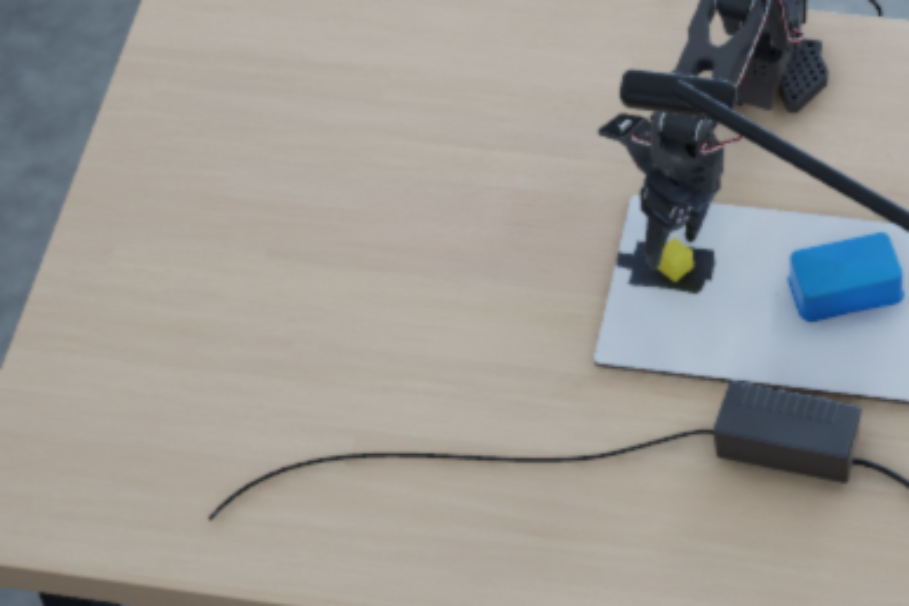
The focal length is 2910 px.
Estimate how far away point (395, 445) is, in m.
2.63
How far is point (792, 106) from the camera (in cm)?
282.5
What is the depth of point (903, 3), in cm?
392.2
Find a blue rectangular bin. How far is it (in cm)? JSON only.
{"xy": [830, 283], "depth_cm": 265.7}
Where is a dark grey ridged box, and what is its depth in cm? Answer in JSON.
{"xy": [780, 433], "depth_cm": 256.1}
